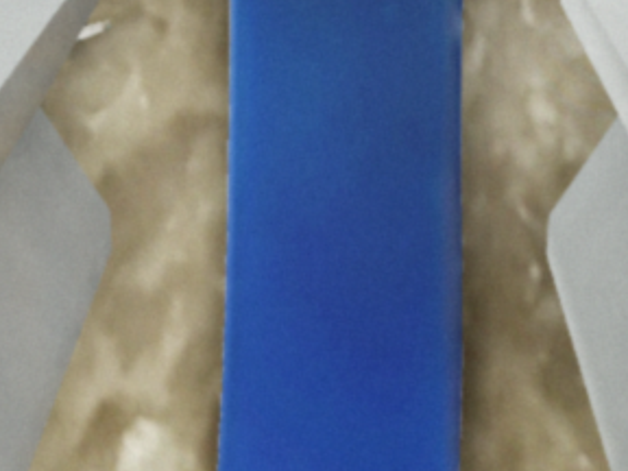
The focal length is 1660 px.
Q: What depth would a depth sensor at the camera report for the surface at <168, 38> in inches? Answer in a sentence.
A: The camera depth at the surface at <168, 38> is 5.1 inches.
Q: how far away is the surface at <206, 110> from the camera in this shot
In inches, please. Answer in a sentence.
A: Measured from the camera, the surface at <206, 110> is 5.0 inches away.
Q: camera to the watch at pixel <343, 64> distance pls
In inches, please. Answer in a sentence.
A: Along the camera's viewing axis, the watch at pixel <343, 64> is 4.9 inches out.
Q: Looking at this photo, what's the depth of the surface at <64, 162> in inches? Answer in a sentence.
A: In camera coordinates, the surface at <64, 162> has a depth of 4.5 inches.
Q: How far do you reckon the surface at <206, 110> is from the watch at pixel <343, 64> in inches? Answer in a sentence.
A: As the crow flies, the surface at <206, 110> to the watch at pixel <343, 64> is 0.4 inches.
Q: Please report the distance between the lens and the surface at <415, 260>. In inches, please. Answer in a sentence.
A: The surface at <415, 260> lies at roughly 4.8 inches from the camera.
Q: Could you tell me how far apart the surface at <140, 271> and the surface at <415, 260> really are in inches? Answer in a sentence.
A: The surface at <140, 271> and the surface at <415, 260> are 0.8 inches apart.
